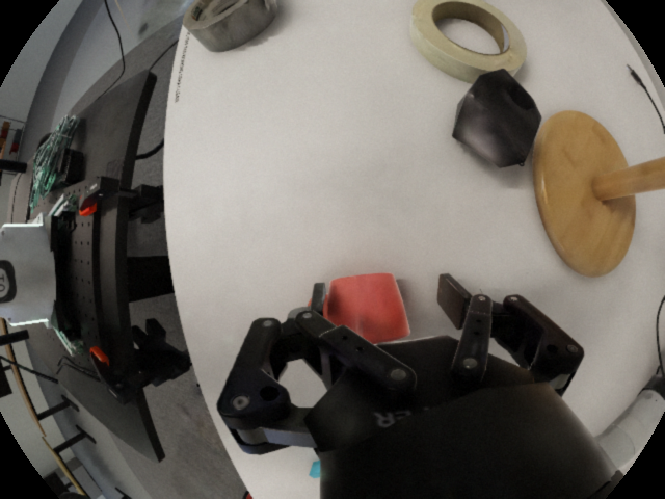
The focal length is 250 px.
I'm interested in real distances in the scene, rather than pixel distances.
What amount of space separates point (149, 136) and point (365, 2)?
148.2 cm

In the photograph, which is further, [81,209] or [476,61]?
[81,209]

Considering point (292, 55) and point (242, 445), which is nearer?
point (242, 445)

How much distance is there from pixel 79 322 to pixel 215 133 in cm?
34.7

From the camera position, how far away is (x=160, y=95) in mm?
1092

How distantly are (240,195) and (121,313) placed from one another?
0.725ft

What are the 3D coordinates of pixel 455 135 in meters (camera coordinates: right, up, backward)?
(0.096, 0.088, -0.169)

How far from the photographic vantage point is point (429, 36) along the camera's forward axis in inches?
5.99

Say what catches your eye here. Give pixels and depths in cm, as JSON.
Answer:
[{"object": "black faceted block", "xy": [505, 117], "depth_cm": 12.2}, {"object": "wooden mug tree", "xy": [577, 229], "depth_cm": 14.7}, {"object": "beige tape roll", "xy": [494, 23], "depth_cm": 14.5}]

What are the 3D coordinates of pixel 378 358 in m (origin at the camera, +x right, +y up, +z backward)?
(0.015, -0.036, -0.079)

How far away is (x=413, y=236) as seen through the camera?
18.6 cm

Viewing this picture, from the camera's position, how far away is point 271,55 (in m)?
0.201

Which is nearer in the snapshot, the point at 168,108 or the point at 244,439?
the point at 244,439

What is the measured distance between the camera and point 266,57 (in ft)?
0.664

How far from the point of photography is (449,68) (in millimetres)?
165

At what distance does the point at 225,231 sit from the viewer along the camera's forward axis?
0.696ft

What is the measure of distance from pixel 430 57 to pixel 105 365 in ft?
1.632

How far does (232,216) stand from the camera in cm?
21.1
